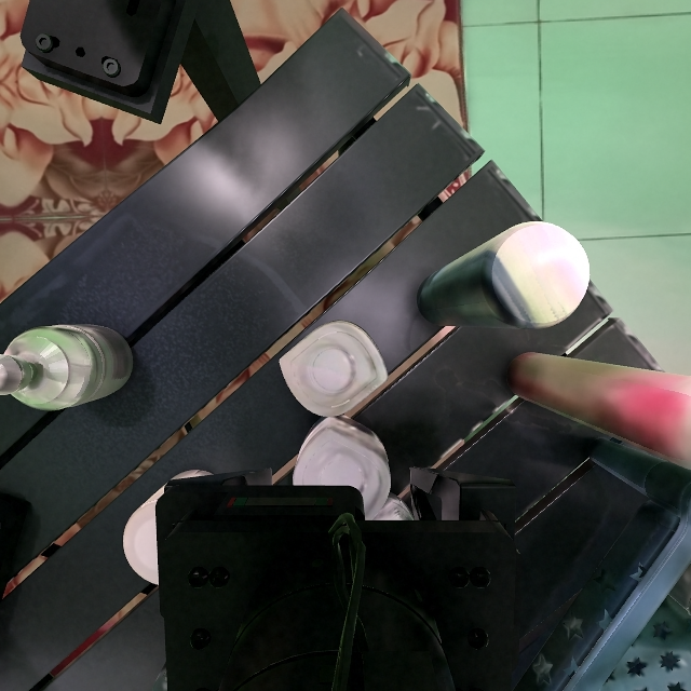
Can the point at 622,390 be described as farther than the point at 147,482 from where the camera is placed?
No

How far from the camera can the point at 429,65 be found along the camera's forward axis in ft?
2.272

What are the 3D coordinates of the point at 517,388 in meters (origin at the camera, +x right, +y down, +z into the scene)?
(0.102, 0.025, 0.215)

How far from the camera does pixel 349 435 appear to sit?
0.199 metres

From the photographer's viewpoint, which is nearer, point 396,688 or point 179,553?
point 396,688

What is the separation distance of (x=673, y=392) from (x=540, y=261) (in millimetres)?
61

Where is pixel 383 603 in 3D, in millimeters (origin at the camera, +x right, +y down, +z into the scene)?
(9, 61, 86)

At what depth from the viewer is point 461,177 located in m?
0.705

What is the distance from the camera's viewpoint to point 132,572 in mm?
243

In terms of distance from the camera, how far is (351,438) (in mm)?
196

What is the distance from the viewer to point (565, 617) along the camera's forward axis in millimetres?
195

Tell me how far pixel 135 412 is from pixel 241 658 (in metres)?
0.195

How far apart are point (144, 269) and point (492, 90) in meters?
0.784

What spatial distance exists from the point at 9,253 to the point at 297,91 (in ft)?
2.674

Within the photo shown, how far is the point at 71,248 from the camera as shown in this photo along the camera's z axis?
9.04 inches

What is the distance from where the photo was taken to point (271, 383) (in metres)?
0.234

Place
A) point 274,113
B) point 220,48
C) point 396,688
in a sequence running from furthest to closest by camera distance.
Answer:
point 220,48 → point 274,113 → point 396,688
